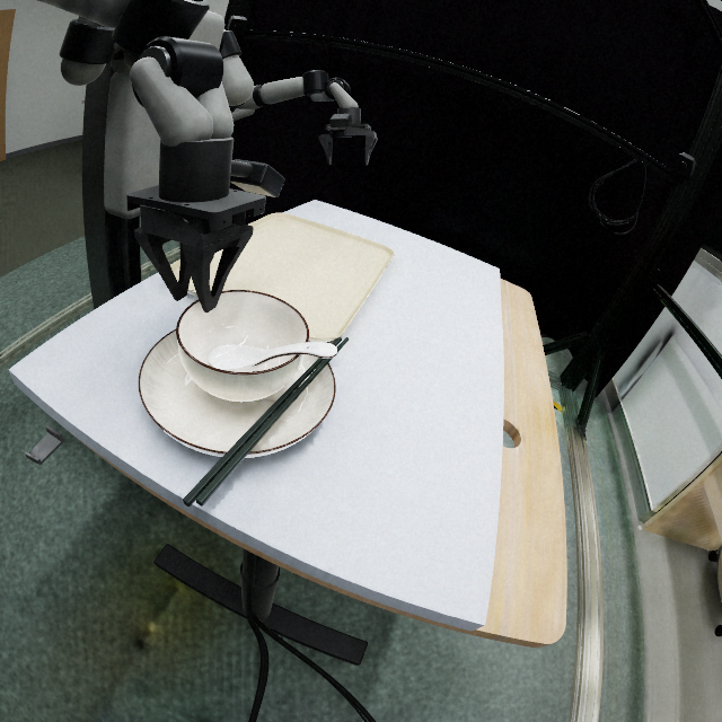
Give me the depth of the point at (363,64).

125.6 cm

Of the white ceramic spoon located at (245,363) and the point at (142,64), which one is farther from the camera?

the white ceramic spoon located at (245,363)

Does the black chopstick located at (254,441) fall at a range of less than 60 cm from the camera? True or false?

true

is the camera less than 300 cm away from the point at (434,227)
True or false?

true

How far apart are the white ceramic spoon located at (245,363) and the point at (363,64) in real space, point to point?

157.4 cm

